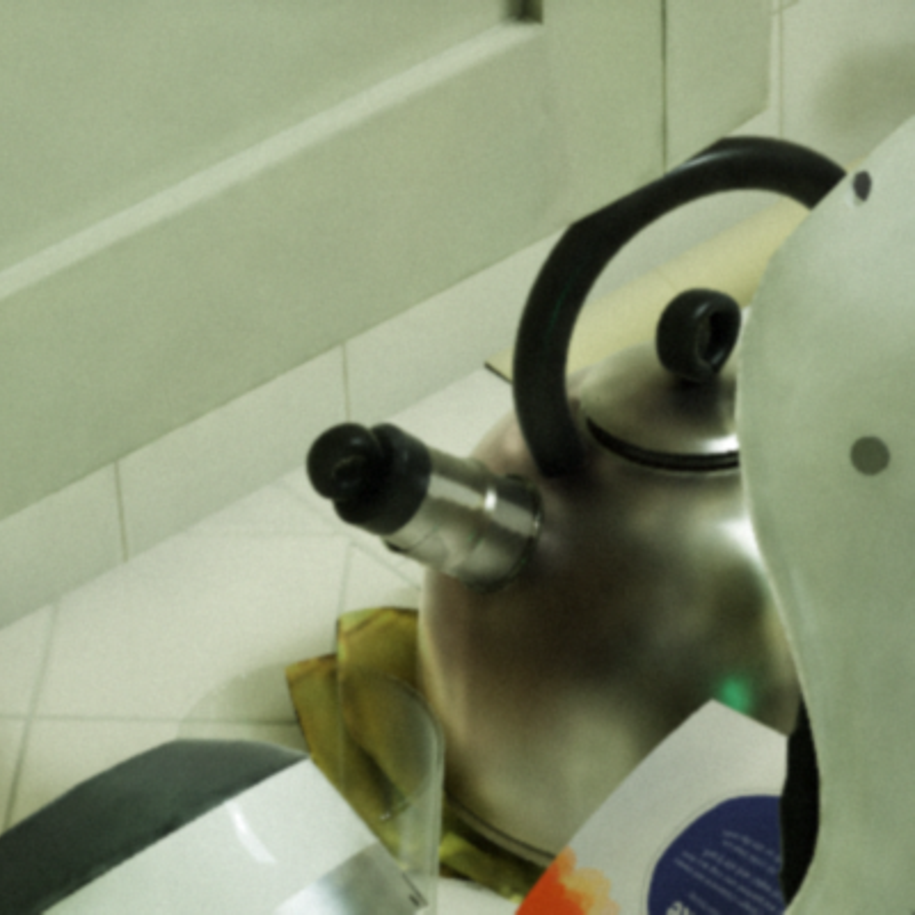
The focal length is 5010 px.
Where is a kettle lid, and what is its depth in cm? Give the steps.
Pixel: (696, 355)
Opposite edges: (659, 461), (662, 311)
Size in the image = sqrt((662 - 659)^2 + (461 - 311)^2) = 150 px
Physical size ≈ 5.1 cm
Distance = focal length * physical size / size in the image = 5010 * 5.1 / 150 = 170.3 cm
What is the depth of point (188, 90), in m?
1.34
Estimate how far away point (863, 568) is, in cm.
105.1
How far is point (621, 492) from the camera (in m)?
1.68
